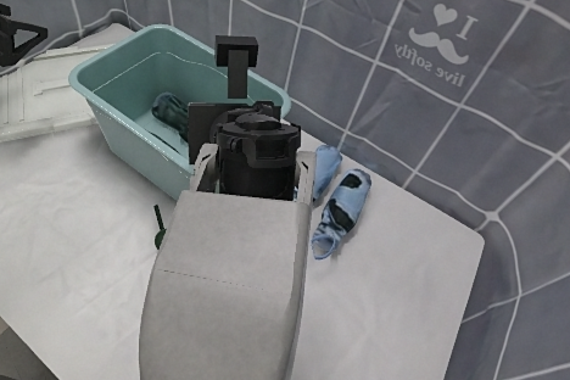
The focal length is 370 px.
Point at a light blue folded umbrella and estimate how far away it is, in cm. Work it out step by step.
Pixel: (348, 189)
Opposite edges: (324, 207), (355, 222)
Apparent size = sqrt((355 - 324)^2 + (222 - 207)^2) = 34 px
True size ≈ 5.9 cm
Depth = focal length * true size / apparent size = 370 * 5.9 / 34 = 64.2 cm
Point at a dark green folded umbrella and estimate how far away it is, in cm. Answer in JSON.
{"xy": [171, 117], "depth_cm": 73.3}
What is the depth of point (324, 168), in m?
0.683
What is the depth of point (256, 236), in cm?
22.7
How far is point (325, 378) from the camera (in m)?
0.525
